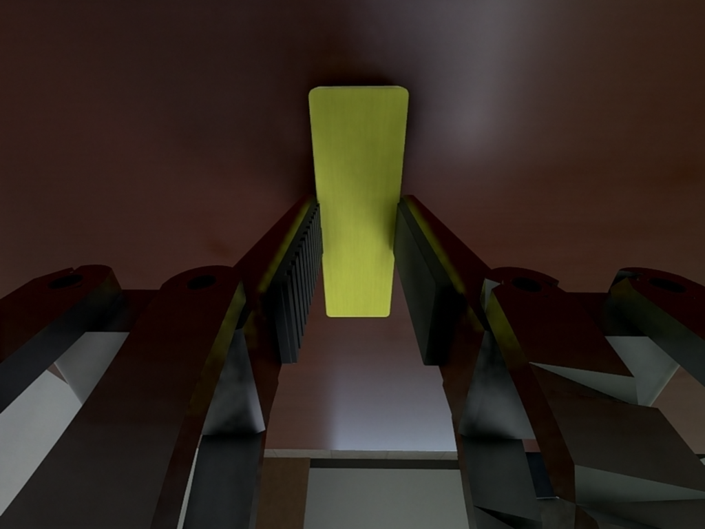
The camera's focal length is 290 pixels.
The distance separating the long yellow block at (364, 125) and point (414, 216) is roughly 31 mm.
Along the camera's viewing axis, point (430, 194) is 124 mm out.
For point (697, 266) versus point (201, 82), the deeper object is point (697, 266).
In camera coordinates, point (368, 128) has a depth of 85 mm.
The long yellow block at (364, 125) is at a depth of 85 mm.
